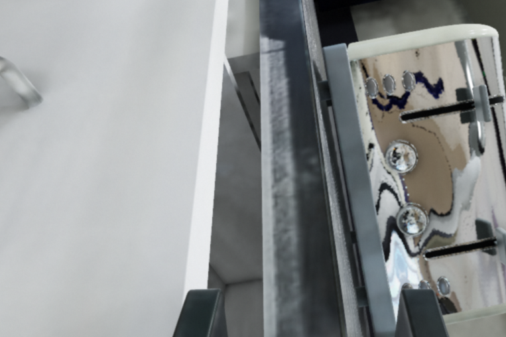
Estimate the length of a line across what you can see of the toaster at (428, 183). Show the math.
True span ≈ 25.8 cm
Endpoints: (403, 33), (453, 323)
Span in the image = sqrt((453 - 403)^2 + (323 - 33)^2) = 294 px
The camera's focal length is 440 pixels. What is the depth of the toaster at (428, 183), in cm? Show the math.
Depth = focal length * true span / span in the image = 440 * 25.8 / 294 = 38.6 cm
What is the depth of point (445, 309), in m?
0.39
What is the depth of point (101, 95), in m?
0.21
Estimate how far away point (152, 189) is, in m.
0.17
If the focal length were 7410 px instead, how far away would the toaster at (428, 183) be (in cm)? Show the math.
Depth = focal length * true span / span in the image = 7410 * 25.8 / 294 = 650.3 cm
